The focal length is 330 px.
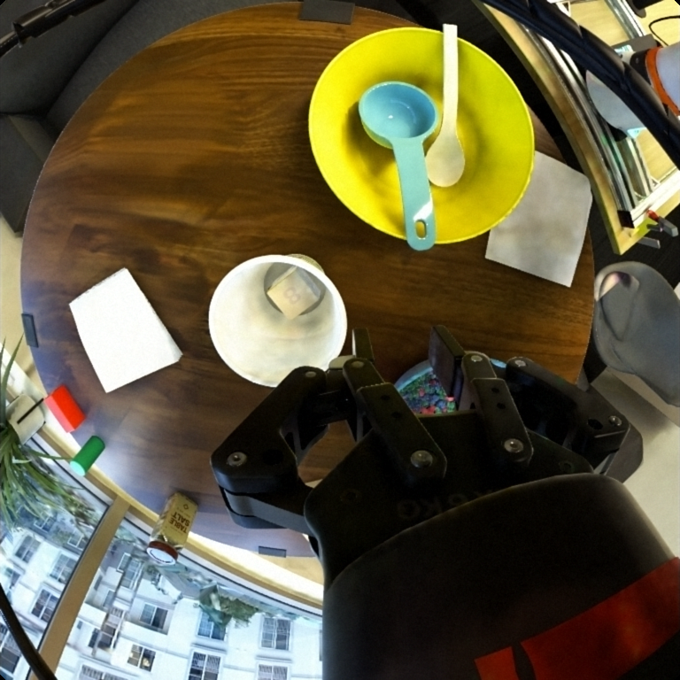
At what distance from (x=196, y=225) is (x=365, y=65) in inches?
8.20

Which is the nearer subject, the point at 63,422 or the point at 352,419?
the point at 352,419

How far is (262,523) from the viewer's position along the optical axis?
0.08 metres

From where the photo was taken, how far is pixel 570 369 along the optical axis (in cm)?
35.2

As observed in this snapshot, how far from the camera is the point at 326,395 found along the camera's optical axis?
11.9 centimetres

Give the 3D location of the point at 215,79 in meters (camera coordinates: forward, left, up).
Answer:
(0.224, 0.116, 0.244)

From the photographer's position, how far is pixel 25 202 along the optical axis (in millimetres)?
639

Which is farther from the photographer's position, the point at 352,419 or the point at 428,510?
the point at 352,419

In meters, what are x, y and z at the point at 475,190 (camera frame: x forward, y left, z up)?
(0.249, -0.118, 0.130)

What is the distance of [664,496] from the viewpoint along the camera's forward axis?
2.757 feet

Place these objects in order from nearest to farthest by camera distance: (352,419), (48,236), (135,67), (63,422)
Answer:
(352,419), (135,67), (48,236), (63,422)

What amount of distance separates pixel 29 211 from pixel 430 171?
466 mm

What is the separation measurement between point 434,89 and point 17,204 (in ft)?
4.04

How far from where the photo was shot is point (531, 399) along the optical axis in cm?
12.1

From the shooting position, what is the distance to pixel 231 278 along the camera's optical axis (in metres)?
0.19

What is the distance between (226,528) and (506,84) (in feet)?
2.18

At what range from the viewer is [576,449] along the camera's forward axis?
8.4 cm
